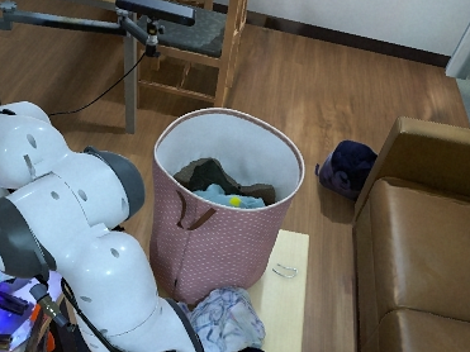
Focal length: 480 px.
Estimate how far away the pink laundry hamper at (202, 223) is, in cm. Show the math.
Actual size ≈ 56.5 cm
Edge pixels: (172, 297), (248, 115)
Apparent size = √((248 − 172)² + (297 − 115)²) = 197 px
Distance = focal length × actual size / apparent size = 480 × 56.5 / 197 = 137.7 cm
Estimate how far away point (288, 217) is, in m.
2.29
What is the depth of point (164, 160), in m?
1.31
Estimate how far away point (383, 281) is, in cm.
168.1
